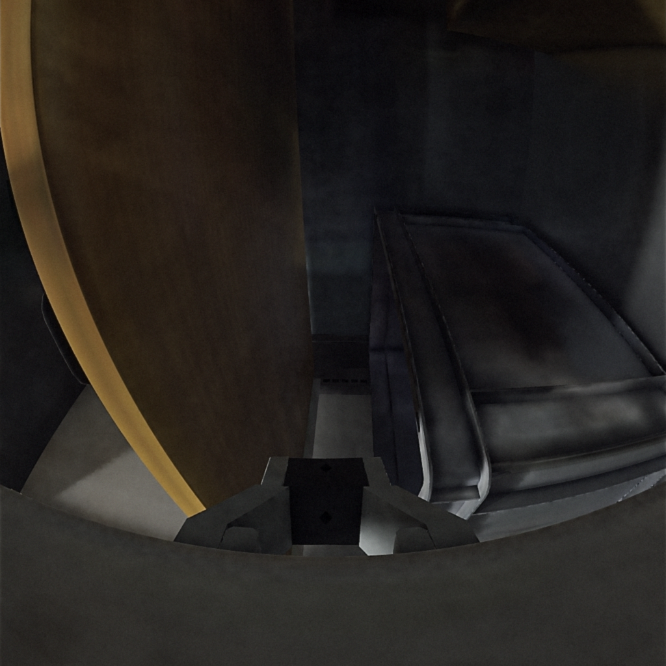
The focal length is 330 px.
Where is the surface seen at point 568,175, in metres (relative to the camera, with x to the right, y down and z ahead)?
(0.400, -0.268, 0.425)

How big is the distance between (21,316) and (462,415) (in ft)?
3.369

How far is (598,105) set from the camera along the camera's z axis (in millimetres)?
300

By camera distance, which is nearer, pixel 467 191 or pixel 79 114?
pixel 79 114

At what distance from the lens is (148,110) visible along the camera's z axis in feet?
0.407

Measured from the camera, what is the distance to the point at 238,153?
0.263 metres

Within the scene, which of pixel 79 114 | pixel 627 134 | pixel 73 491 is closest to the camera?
pixel 79 114

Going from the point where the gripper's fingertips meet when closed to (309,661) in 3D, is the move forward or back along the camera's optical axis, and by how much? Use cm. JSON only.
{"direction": "back", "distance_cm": 6.8}

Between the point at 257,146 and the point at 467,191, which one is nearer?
the point at 257,146

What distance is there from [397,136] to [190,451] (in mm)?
647

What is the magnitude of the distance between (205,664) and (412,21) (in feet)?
2.524

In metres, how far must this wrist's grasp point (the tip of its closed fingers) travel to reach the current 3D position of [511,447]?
0.197

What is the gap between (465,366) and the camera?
0.292 m

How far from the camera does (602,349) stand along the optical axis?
0.979ft

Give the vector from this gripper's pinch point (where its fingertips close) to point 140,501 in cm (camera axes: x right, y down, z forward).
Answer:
(-43.5, 34.3, 51.7)

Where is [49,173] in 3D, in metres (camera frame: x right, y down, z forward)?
(-0.096, -0.054, 0.075)

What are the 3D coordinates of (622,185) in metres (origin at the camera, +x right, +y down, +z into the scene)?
(0.394, -0.200, 0.300)

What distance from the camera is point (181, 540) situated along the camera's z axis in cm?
4.3

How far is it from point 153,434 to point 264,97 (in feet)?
1.228

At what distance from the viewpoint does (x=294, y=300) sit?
0.591 metres

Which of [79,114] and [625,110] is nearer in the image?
[79,114]

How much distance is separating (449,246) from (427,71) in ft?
1.215

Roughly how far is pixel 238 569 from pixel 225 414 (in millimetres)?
238

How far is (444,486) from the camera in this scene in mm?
204

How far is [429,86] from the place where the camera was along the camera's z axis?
0.512 metres

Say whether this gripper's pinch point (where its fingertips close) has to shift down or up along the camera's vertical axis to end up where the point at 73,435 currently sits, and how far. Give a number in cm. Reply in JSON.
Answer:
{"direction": "down", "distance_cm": 25.8}

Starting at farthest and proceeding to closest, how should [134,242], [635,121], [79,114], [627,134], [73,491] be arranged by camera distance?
[73,491] > [627,134] > [635,121] > [134,242] > [79,114]
